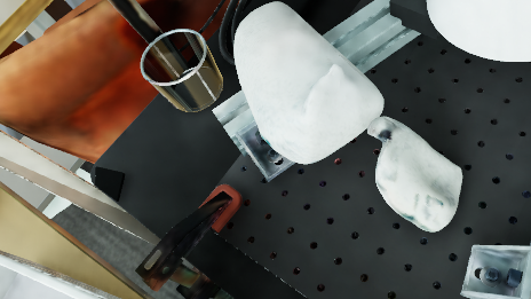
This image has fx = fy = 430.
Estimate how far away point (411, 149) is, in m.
0.331
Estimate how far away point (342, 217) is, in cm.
37.2
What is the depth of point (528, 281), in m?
0.285
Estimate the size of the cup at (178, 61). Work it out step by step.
True span ≈ 8.6 cm
Endpoints: (155, 38), (216, 99)
Span in pixels = √((216 − 155)² + (99 − 38)²) = 86 px
